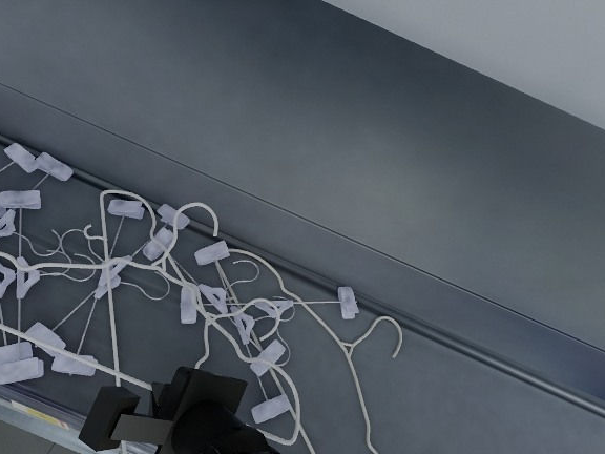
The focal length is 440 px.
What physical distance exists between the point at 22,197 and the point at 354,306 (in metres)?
0.517

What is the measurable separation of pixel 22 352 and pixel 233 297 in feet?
0.913

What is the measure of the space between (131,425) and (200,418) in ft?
0.189

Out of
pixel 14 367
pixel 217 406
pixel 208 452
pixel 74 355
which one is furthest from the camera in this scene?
pixel 14 367

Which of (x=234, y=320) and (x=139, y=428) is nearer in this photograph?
(x=139, y=428)

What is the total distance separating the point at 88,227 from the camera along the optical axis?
642mm

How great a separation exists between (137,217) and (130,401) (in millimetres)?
390

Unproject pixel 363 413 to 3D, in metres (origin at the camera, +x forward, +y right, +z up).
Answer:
(0.635, 0.088, -0.267)

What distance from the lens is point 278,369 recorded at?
1.659ft

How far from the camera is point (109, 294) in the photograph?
0.608m

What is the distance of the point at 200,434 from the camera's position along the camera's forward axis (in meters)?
0.368

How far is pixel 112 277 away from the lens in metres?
0.630

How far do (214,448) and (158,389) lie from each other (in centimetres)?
12.3

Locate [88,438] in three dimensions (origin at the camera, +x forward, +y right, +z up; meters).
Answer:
(0.342, -0.166, -0.165)

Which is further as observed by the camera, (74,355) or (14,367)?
(14,367)

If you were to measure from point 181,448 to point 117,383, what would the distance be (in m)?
0.234

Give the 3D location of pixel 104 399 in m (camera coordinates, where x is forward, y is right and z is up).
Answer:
(0.349, -0.157, -0.137)

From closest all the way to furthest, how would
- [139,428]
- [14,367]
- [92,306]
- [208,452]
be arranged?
1. [208,452]
2. [139,428]
3. [14,367]
4. [92,306]

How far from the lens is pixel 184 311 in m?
0.621

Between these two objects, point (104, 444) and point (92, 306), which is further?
point (92, 306)

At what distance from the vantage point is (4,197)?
625 mm

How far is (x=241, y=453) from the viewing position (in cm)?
37.2

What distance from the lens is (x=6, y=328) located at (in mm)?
475
